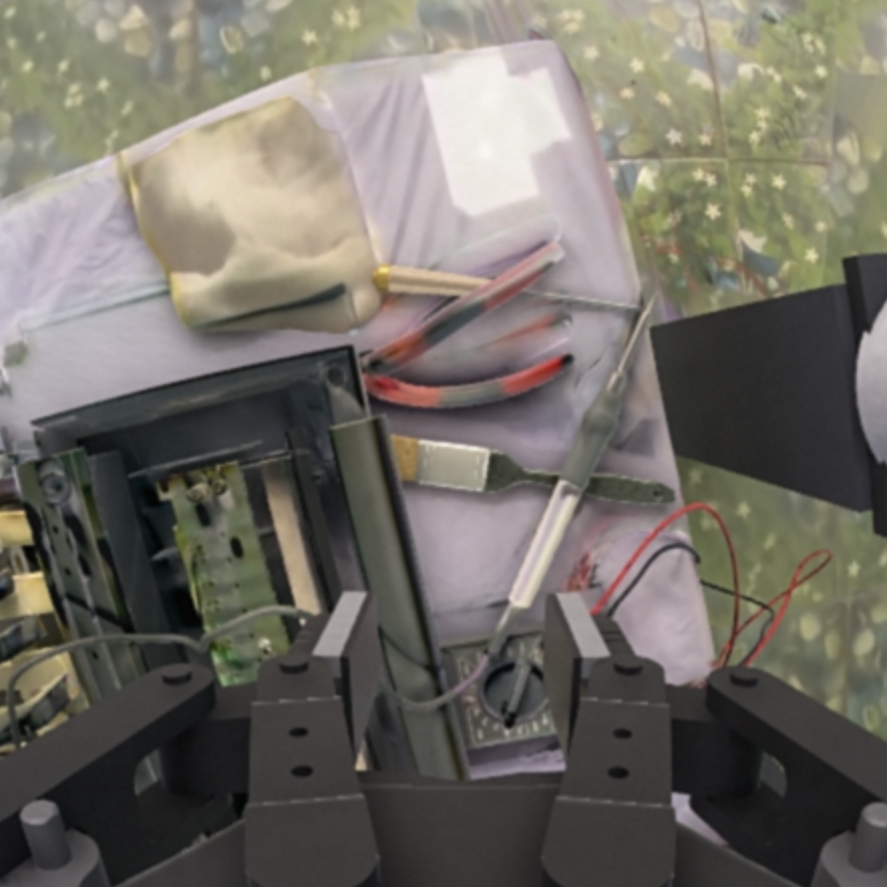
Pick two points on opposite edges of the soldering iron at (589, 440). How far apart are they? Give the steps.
Real size ≈ 20.4 cm
Opposite edges: (486, 655), (653, 308)
Size in the image = √((653 − 486)² + (655 − 308)²) = 385 px
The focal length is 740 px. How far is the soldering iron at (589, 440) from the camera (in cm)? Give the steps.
Distance = focal length × real size / size in the image = 740 × 20.4 / 385 = 39.2 cm
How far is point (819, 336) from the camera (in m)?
0.420
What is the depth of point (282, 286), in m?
0.356
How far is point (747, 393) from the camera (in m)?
0.552
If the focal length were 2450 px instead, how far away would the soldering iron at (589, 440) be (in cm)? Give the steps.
Distance = focal length × real size / size in the image = 2450 × 20.4 / 385 = 129.8 cm
